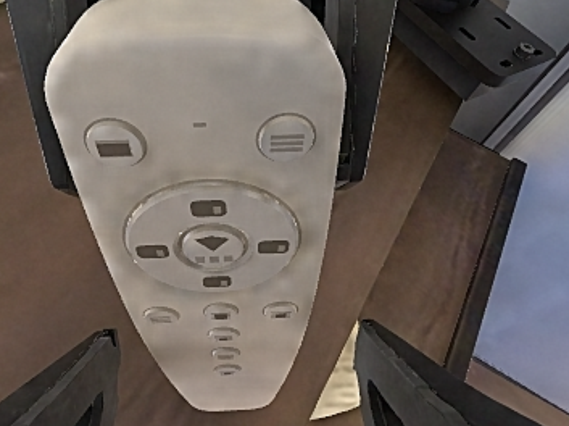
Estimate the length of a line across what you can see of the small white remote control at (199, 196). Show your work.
Physical size ≈ 4.0 cm
Edge pixels: (93, 233), (339, 148)
Apparent size = √((339 − 93)² + (233 − 148)²) = 260 px
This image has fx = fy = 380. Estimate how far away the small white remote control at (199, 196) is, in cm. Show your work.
Depth = focal length × physical size / apparent size = 380 × 4.0 / 260 = 5.8 cm
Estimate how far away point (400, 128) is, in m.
0.281
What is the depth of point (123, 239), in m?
0.062
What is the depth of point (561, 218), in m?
0.579
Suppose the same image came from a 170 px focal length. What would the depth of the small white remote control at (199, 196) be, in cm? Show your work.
Depth = focal length × physical size / apparent size = 170 × 4.0 / 260 = 2.6 cm
